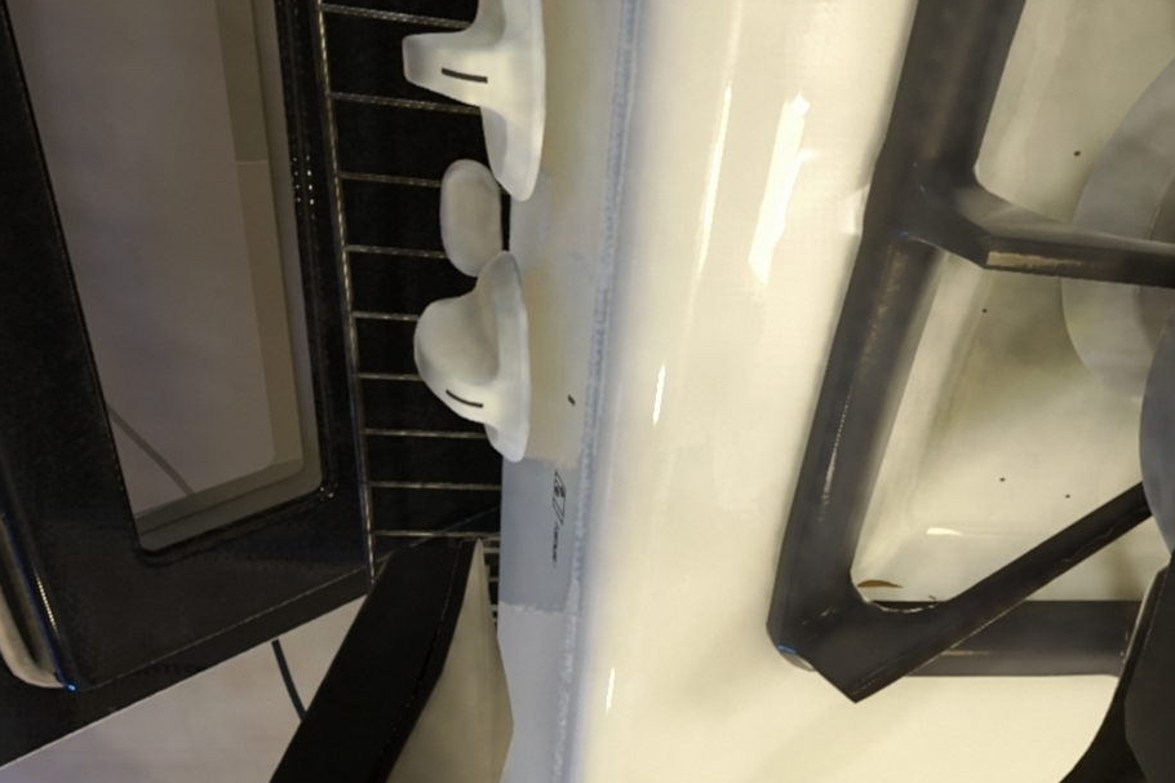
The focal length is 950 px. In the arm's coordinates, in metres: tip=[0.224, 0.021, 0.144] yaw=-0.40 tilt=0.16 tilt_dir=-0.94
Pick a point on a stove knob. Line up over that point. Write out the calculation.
Stove knob: pixel (511, 49)
Going straight down, the gripper lands at: (679, 172)
Gap right in the picture ≈ -0.031 m
Gap up in the picture ≈ 0.014 m
Picture right, in the arm's axes = (cos(yaw), sin(yaw)) = (cos(-0.40), sin(-0.40)) = (0.921, -0.389)
Picture up, in the arm's axes = (-sin(yaw), cos(yaw)) = (0.389, 0.921)
Move = gap right × picture right + gap up × picture up = -0.031 × (0.921, -0.389) + 0.014 × (0.389, 0.921) = (-0.023, 0.025) m
New position = tip + move = (0.224, 0.021) + (-0.023, 0.025) = (0.201, 0.046) m
Length of the move = √((-0.023)² + 0.025²) = 0.034 m
Lined up before the move (within 0.02 m)? 0.034 ≥ 0.02, so no
